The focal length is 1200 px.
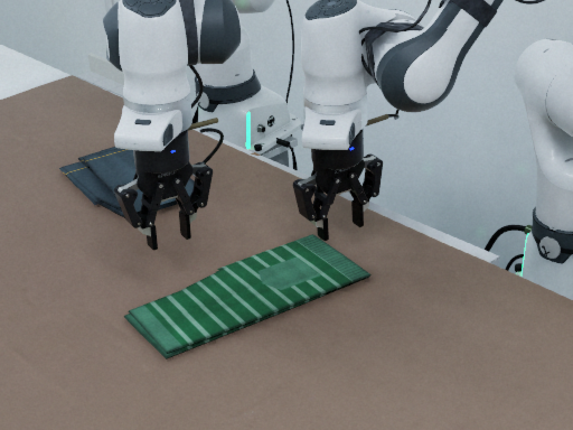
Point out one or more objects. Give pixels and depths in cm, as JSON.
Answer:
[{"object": "short trousers", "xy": [227, 305], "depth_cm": 167.4}]

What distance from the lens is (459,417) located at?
1.44 meters

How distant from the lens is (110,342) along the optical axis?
1.63 meters

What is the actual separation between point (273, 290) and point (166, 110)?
0.32 m

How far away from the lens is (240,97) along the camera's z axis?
7.556 ft

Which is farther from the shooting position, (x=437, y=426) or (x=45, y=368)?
(x=45, y=368)

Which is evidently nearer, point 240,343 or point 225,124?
point 240,343

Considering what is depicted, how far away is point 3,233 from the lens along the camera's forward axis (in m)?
1.92

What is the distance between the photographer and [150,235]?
5.404 feet

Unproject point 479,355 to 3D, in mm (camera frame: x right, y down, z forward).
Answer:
(251, 182, 1551)

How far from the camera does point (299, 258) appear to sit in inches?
69.98

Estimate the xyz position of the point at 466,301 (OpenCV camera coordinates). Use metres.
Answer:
(0.250, 0.121, 1.665)

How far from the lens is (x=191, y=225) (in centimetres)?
190.5

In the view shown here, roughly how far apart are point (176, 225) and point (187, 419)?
0.50 m

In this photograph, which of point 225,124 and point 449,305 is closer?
point 449,305

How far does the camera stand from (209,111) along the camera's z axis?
231.9 centimetres

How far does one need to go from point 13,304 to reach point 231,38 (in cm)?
50.0

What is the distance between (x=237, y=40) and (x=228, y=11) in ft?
0.14
